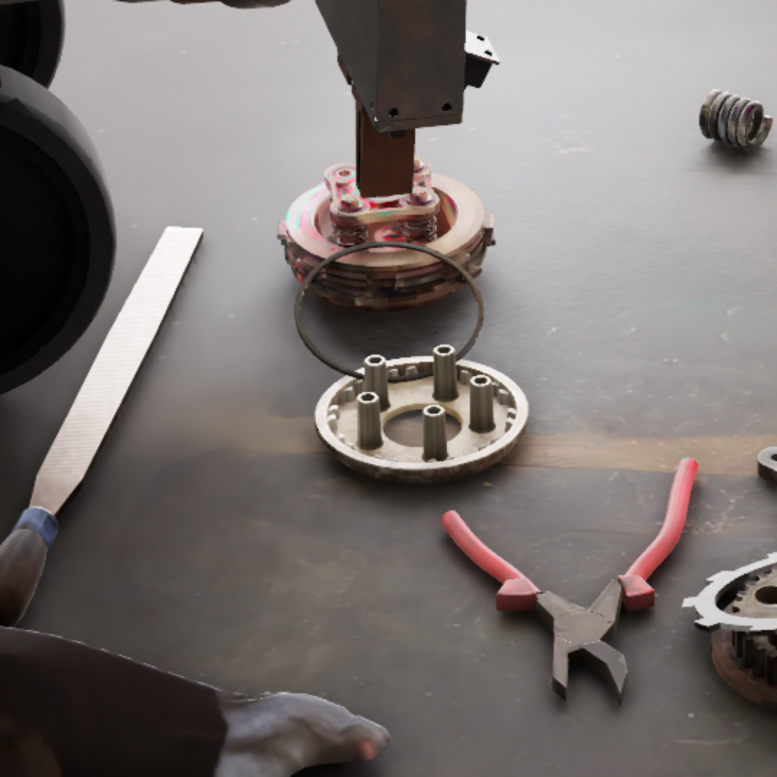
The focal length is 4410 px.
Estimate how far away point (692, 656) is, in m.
2.043
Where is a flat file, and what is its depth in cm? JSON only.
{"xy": [92, 411], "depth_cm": 223.9}
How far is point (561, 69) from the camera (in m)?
2.551
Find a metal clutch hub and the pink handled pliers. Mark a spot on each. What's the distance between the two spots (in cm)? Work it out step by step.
Metal clutch hub: at (492, 405), depth: about 220.9 cm
Pink handled pliers: at (570, 637), depth: about 204.7 cm
Difference in the image plane: about 10.9 cm
Depth difference = 220.9 - 204.7 = 16.2 cm
Total distance = sqrt(difference in the image plane^2 + depth difference^2) = sqrt(10.9^2 + 16.2^2) = 19.5 cm
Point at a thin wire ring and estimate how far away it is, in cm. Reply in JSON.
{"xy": [454, 265], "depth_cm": 229.8}
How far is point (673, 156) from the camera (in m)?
2.454
